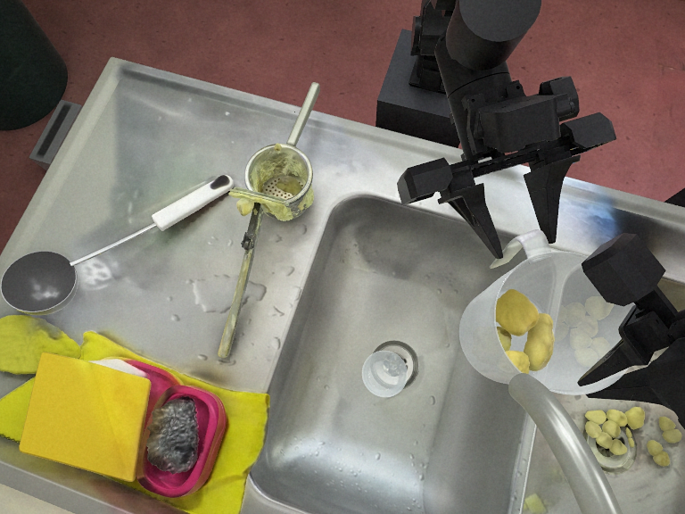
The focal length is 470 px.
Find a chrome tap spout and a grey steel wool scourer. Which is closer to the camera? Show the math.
Chrome tap spout: at (546, 411), depth ≈ 23.4 cm
Grey steel wool scourer: at (179, 422), depth ≈ 53.6 cm
Depths: 23.4 < 53.6
Answer: chrome tap spout
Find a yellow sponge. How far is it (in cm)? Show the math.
Pixel: (86, 394)
Opposite edges: (29, 401), (143, 430)
Size in pixels = √((143 - 29)² + (430 - 401)²) = 118 px
Physical size ≈ 12.7 cm
Distance = focal length × physical size / size in pixels = 470 × 12.7 / 118 = 50.6 cm
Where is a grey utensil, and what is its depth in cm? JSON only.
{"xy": [26, 285], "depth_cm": 61.4}
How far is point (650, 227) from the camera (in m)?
0.64
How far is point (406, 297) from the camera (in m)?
0.78
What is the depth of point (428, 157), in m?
0.68
